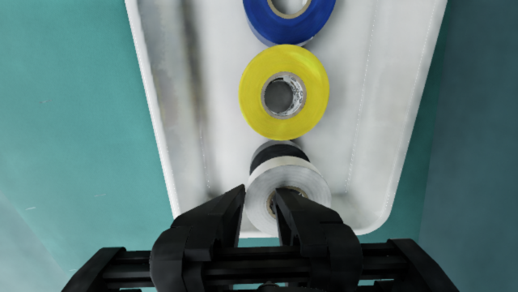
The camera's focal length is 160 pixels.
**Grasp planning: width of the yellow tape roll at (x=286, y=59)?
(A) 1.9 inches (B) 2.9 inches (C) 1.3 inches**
B

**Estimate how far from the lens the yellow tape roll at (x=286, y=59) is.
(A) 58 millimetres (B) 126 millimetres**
B

